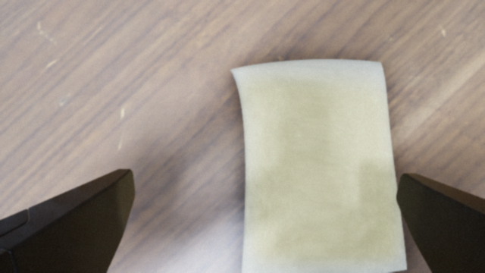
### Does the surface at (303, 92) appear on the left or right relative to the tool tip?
right

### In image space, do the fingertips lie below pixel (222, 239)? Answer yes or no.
no

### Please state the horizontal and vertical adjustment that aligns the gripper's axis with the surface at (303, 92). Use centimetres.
2.3 centimetres right, then 1.5 centimetres up

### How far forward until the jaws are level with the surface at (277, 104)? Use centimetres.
6.2 centimetres

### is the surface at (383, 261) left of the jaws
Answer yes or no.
no

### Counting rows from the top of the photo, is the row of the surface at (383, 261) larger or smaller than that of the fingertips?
larger

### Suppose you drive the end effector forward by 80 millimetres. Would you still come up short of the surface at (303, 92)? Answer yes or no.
no

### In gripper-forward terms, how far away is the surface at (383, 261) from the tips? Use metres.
0.028 metres

